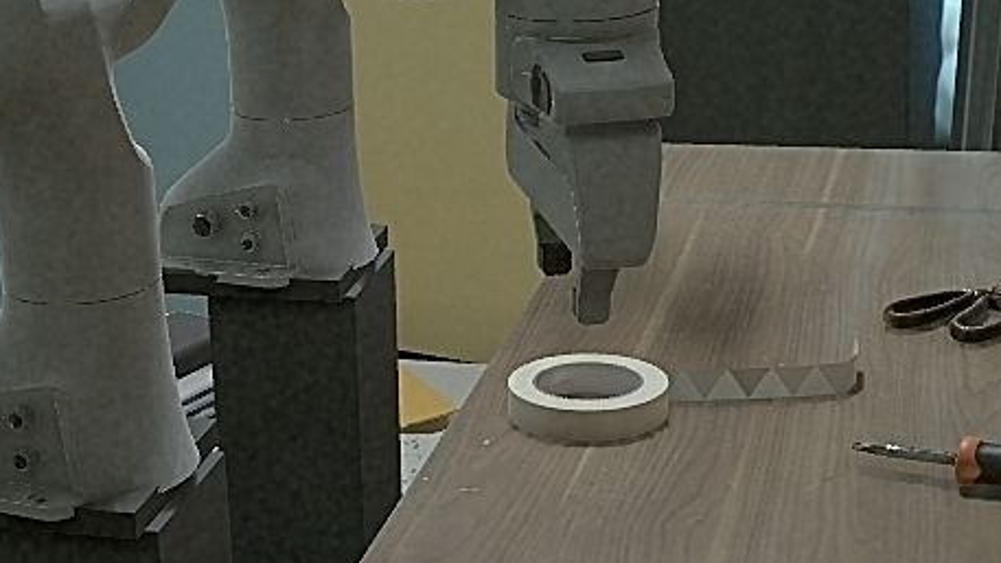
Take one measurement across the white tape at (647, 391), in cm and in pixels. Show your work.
Real size ≈ 26.5 cm
Edge pixels: (508, 401), (854, 383)
Size in the image = √((854 − 508)² + (401 − 383)²) = 346 px
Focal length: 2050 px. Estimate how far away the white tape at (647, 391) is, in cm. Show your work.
Distance = focal length × real size ÷ size in the image = 2050 × 26.5 ÷ 346 = 157.0 cm
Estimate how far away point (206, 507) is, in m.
1.483
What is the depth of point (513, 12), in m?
1.097
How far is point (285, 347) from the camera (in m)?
1.863
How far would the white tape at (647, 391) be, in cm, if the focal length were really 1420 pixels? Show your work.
Distance = focal length × real size ÷ size in the image = 1420 × 26.5 ÷ 346 = 108.8 cm
